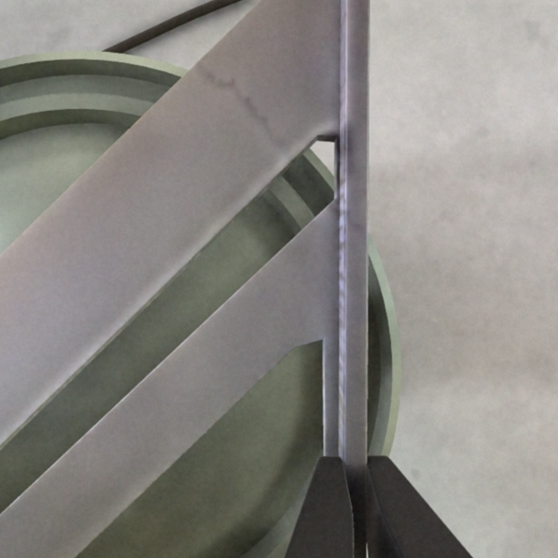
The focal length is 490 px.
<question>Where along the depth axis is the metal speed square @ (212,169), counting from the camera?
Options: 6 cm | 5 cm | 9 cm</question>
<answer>9 cm</answer>
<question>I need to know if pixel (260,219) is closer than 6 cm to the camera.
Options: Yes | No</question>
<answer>No</answer>
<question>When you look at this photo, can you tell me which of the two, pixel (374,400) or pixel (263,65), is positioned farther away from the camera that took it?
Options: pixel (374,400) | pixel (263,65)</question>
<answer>pixel (374,400)</answer>
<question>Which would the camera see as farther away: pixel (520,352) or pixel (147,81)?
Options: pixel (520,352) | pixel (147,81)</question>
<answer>pixel (520,352)</answer>
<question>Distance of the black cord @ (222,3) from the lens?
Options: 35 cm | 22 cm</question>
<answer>35 cm</answer>
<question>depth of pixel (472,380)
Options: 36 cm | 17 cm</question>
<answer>36 cm</answer>
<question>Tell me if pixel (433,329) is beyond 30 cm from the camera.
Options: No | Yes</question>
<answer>Yes</answer>
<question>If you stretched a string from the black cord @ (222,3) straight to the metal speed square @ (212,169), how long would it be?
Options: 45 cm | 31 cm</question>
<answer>31 cm</answer>
